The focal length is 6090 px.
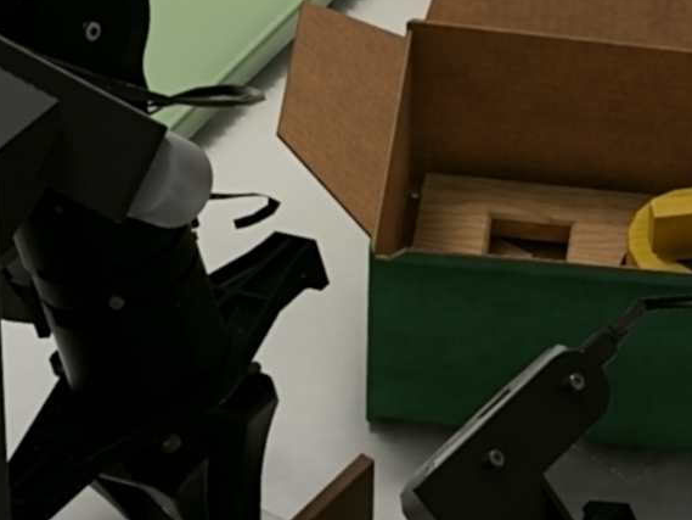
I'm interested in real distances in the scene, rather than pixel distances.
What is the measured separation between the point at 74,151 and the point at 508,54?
61.2 centimetres

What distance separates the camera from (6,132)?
5.484 ft

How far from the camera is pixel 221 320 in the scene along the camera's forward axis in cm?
209.3

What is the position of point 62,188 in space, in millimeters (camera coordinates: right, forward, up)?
(-78, 1685, 20)

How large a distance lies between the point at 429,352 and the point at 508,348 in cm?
2.9

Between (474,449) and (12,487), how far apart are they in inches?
6.38

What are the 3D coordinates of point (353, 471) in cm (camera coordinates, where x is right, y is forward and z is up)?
(0.3, 213.8, -7.4)

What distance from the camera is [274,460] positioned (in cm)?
224.1

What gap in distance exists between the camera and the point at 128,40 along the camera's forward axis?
2.019 meters

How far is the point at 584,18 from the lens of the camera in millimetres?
2270

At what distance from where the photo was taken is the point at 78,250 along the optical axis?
2.044 metres

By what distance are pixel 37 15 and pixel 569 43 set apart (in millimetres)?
337

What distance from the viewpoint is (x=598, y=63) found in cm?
227.7

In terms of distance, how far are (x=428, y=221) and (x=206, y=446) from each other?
0.688 feet

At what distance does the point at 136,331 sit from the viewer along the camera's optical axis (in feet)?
6.763

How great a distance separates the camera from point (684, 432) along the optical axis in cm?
223.3

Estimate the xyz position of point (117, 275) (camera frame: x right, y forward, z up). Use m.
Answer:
(-0.077, 2.052, -0.005)
